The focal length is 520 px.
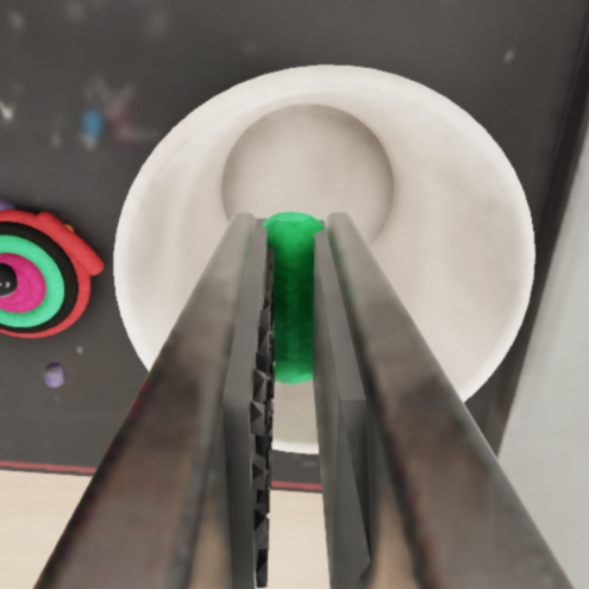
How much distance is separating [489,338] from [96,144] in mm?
115

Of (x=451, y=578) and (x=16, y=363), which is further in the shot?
(x=16, y=363)

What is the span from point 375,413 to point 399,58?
122 millimetres

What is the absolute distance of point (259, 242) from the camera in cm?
7.3

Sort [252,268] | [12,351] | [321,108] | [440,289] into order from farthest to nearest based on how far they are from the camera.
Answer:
1. [12,351]
2. [321,108]
3. [440,289]
4. [252,268]

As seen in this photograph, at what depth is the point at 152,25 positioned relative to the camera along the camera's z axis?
0.428 feet

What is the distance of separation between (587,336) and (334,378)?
14.1 centimetres

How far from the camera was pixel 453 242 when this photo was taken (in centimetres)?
10.9

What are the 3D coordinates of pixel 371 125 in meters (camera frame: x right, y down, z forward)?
(0.020, -0.043, 0.130)

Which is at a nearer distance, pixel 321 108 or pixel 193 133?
pixel 193 133

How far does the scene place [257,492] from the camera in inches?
2.03

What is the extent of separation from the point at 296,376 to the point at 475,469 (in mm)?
54

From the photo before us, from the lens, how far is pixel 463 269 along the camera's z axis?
105mm

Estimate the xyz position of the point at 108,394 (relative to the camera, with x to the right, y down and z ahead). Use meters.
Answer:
(-0.064, 0.034, 0.180)

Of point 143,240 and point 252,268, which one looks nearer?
point 252,268

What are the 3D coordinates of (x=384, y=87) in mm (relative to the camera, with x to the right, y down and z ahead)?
(13, -30, 72)

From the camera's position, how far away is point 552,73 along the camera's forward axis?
0.452 ft

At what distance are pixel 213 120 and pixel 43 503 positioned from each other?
0.626 feet

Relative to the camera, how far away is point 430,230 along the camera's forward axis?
121 millimetres

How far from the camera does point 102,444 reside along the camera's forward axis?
0.189 m

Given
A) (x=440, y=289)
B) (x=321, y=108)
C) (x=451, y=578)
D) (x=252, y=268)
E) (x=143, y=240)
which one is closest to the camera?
(x=451, y=578)

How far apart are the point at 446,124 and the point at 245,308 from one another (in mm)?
44

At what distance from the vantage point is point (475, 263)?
0.101 meters
